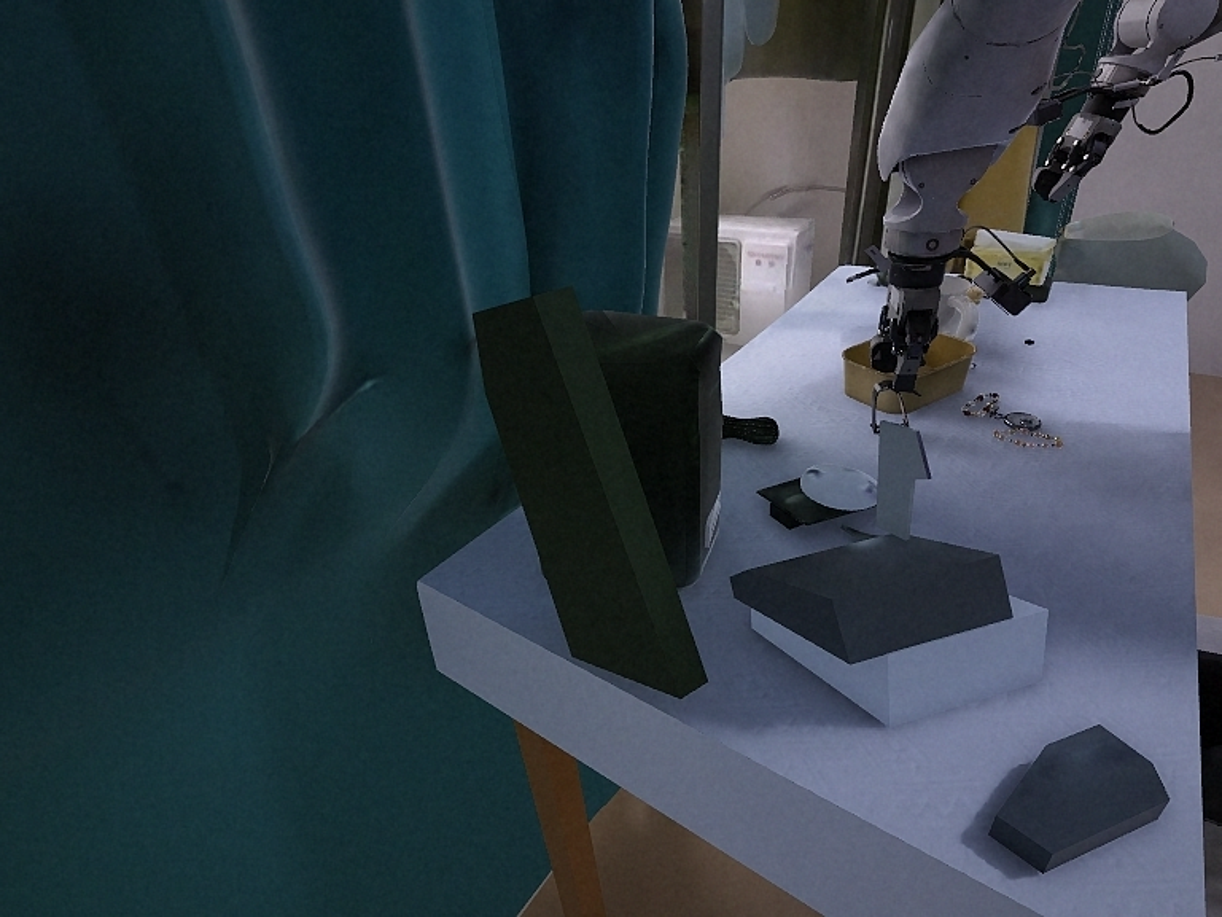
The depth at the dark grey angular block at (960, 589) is 44.9 cm.
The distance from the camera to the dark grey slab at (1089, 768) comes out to 41.0 cm.
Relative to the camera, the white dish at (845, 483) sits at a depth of 65.1 cm.
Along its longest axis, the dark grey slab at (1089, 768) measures 11.6 cm.
